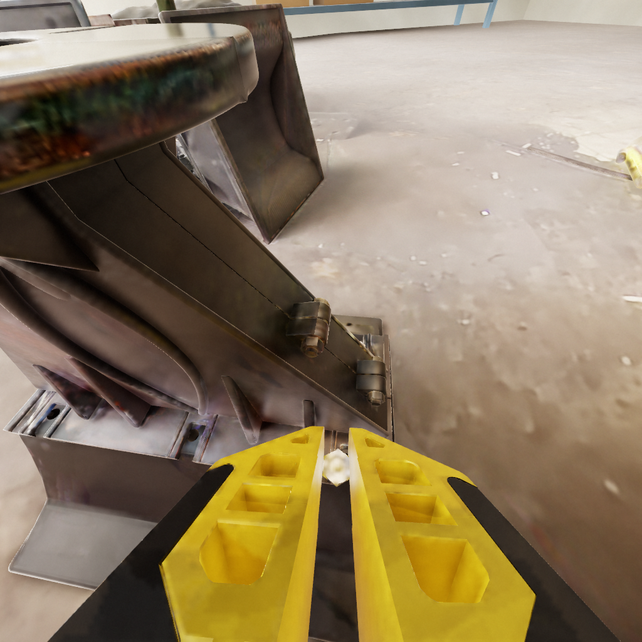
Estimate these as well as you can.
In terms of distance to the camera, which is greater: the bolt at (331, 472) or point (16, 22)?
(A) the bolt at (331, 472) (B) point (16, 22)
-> B
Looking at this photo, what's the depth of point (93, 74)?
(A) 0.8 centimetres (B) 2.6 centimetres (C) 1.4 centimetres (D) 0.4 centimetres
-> B
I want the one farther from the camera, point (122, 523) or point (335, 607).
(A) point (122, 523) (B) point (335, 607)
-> A
